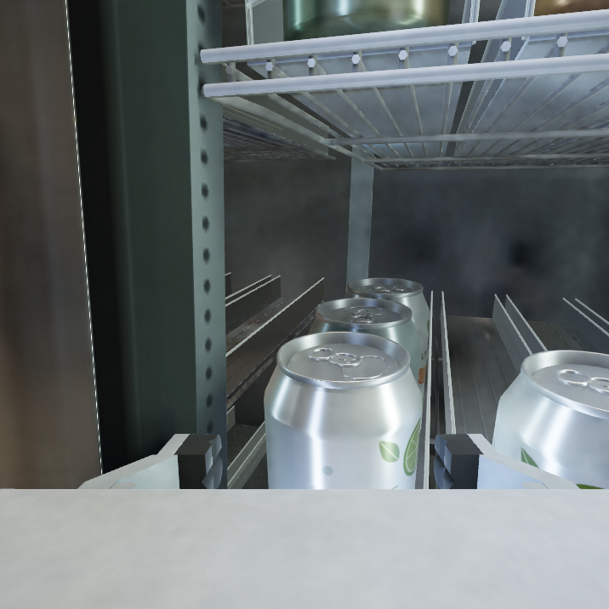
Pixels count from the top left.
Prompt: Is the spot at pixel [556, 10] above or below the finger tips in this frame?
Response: above

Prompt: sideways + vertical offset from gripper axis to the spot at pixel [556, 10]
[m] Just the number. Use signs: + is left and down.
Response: (-0.074, -0.145)

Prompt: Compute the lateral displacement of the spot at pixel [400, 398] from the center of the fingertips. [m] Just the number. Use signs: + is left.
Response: -0.026

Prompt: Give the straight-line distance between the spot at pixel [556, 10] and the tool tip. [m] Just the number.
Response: 0.164

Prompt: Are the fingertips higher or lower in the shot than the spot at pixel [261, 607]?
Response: higher

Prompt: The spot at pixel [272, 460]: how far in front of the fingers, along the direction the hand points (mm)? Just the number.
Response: 19

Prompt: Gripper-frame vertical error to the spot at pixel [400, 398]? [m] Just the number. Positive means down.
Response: -0.016

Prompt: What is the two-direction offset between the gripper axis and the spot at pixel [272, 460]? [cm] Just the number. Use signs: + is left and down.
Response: (2.2, 1.3)

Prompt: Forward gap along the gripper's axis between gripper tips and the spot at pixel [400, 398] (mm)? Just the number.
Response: 10

